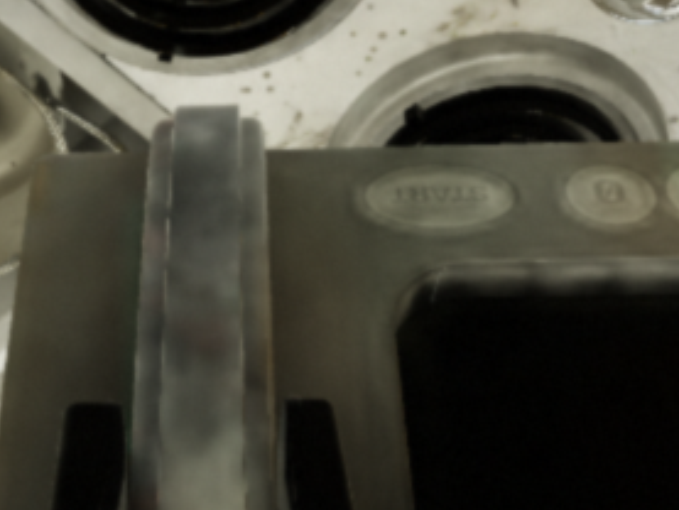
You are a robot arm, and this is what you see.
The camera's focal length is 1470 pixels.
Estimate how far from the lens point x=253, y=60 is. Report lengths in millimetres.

about 535 mm

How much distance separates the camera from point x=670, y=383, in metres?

about 0.233 m

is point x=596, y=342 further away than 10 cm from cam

yes

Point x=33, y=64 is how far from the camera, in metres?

about 0.581 m

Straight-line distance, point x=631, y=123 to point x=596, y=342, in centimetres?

about 34.2 cm

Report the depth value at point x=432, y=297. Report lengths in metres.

about 0.243 m

